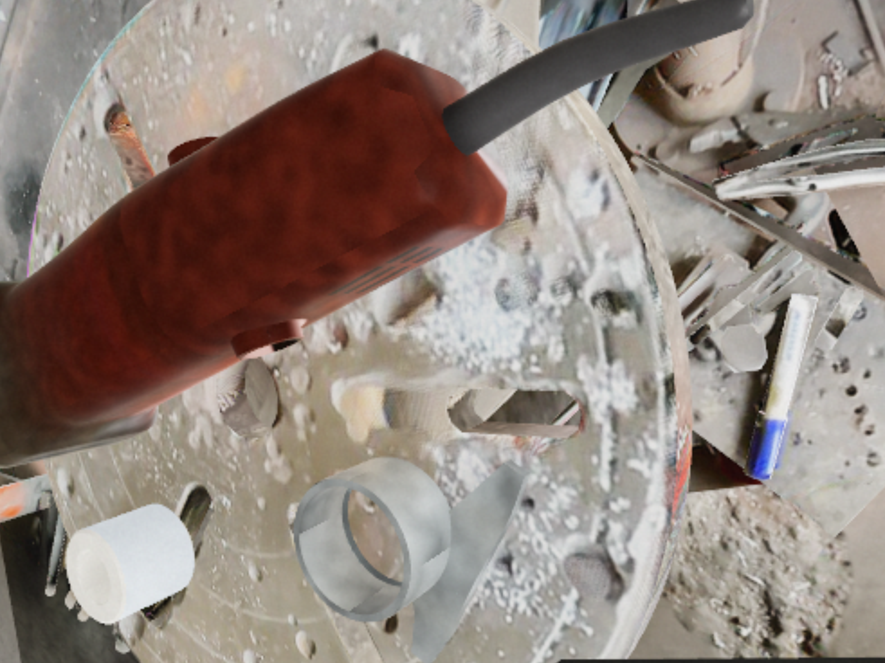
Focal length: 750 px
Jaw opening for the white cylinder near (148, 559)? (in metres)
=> 0.045 m
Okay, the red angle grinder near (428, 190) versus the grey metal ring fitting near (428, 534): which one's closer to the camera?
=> The red angle grinder
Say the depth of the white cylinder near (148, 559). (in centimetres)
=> 26.3 cm
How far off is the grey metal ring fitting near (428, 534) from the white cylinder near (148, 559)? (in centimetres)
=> 11.9 cm
